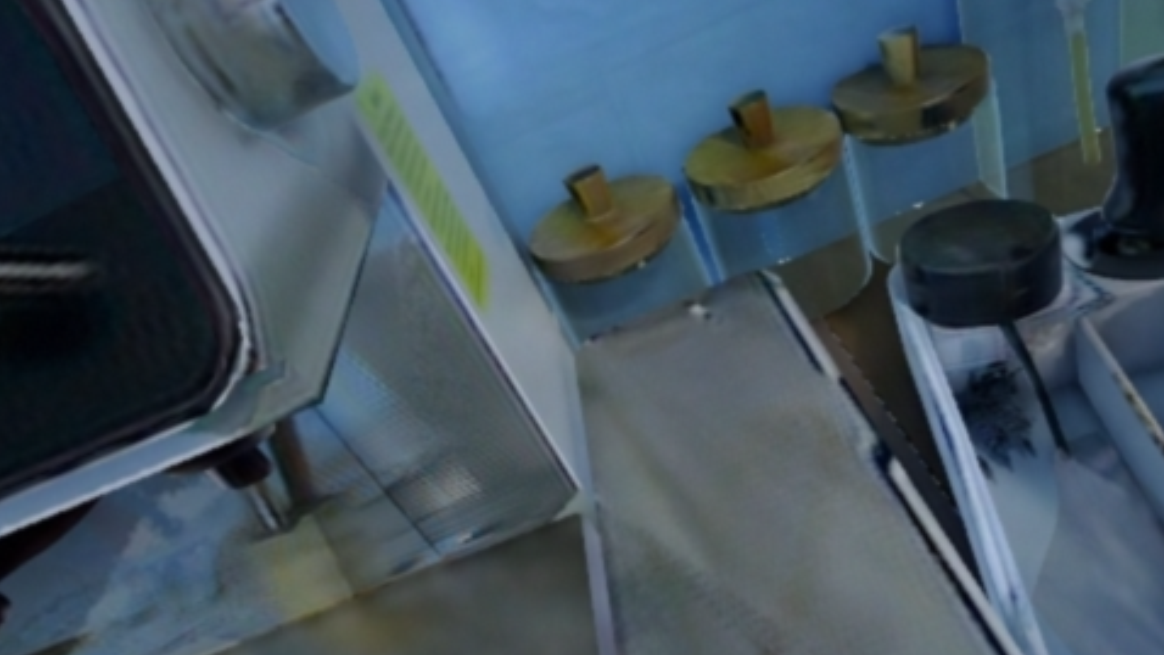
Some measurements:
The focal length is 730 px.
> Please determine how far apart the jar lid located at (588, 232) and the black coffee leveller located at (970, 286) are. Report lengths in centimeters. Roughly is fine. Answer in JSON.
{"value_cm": 20}
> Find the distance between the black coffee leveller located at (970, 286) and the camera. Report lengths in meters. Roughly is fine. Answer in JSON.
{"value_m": 0.31}
